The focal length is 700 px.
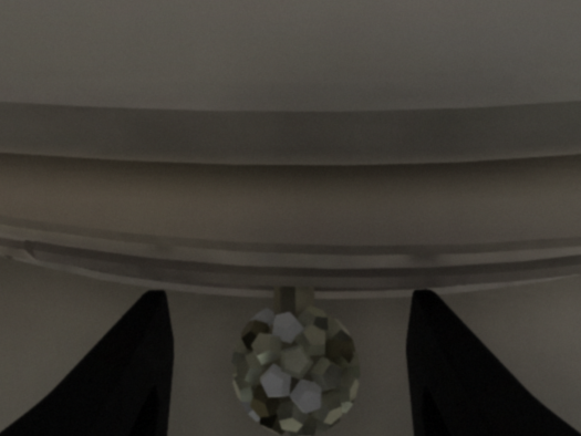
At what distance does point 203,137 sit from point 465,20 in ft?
0.091

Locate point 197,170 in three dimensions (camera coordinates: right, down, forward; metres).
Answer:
(-0.011, -0.006, 0.085)

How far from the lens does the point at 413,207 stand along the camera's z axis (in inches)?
3.28

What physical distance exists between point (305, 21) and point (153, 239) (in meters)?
0.033

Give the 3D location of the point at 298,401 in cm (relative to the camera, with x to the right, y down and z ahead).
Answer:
(0.1, 2.8, 10.7)

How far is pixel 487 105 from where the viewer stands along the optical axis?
0.217 feet

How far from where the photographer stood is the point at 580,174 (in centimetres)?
8.4

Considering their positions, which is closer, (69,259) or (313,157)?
(313,157)

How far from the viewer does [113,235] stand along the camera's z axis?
84 mm

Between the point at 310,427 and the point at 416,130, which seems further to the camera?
the point at 310,427

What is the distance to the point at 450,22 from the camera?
6.7 centimetres

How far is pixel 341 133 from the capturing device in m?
0.069

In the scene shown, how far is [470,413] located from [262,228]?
3.1 cm

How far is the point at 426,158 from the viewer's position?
0.251 ft

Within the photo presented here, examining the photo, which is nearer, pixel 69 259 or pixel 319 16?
pixel 319 16

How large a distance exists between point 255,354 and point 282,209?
3.7 cm

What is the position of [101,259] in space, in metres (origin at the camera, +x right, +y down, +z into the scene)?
(-0.028, 0.006, 0.103)

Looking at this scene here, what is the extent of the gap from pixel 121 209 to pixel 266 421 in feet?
0.155

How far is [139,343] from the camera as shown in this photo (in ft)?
0.303

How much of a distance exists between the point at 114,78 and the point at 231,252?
2.8 centimetres

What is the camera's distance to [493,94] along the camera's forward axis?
0.066m
